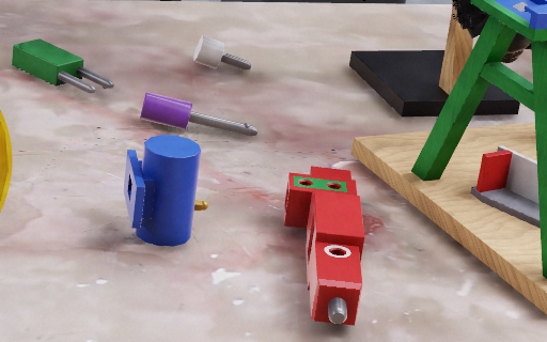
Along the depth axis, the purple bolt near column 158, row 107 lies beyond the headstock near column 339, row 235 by 6.2 inches.
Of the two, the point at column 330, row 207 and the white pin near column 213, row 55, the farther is the white pin near column 213, row 55.
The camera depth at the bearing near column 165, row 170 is 32.6 inches.
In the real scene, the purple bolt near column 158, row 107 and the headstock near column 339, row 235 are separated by 7.6 inches, point to point.
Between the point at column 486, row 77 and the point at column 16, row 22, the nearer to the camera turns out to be the point at column 486, row 77.
